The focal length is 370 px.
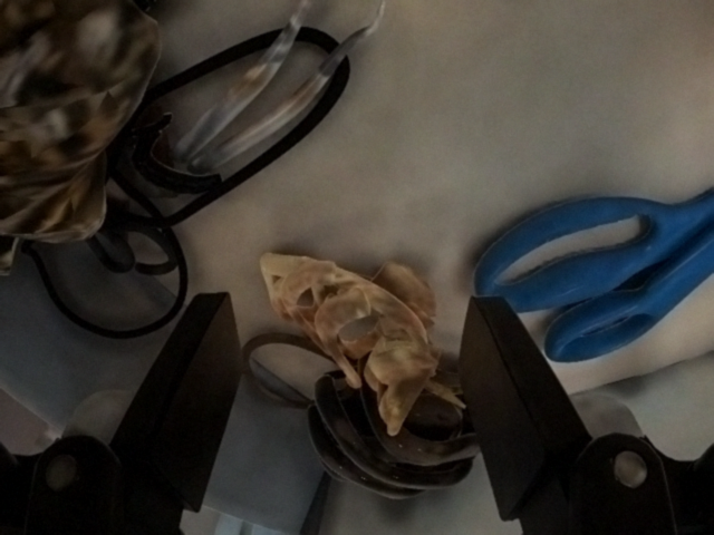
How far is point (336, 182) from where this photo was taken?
0.091 metres

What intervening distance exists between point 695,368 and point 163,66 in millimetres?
221

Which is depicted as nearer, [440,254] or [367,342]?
[440,254]

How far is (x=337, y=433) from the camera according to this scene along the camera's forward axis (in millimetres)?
127

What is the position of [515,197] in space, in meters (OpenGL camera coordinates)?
(0.039, 0.017, -0.084)

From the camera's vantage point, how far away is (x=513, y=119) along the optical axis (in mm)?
70

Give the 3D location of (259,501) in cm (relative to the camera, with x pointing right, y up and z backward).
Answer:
(-4.9, -11.8, -15.7)

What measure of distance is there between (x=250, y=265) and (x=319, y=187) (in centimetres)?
4.2

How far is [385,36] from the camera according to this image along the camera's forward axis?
6.3 cm

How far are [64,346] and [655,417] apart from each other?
23.8 cm

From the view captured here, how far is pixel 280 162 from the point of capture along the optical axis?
8.9 centimetres

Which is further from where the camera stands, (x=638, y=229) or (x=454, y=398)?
(x=454, y=398)

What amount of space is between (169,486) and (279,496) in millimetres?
158

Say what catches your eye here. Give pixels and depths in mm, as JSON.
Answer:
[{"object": "thin hair tie", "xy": [176, 309], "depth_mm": 121}, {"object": "long hair tie", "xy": [315, 118], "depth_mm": 74}, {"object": "small black clip", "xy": [145, 171], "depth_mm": 81}, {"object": "blue scissors", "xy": [673, 229], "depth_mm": 71}, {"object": "small hair tie", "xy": [109, 229], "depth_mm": 103}, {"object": "brown hair band", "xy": [279, 336], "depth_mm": 141}]

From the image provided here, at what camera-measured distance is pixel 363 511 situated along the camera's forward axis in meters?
0.163

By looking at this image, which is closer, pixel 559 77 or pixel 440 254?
pixel 559 77

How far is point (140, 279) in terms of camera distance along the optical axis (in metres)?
0.136

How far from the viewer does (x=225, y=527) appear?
169 millimetres
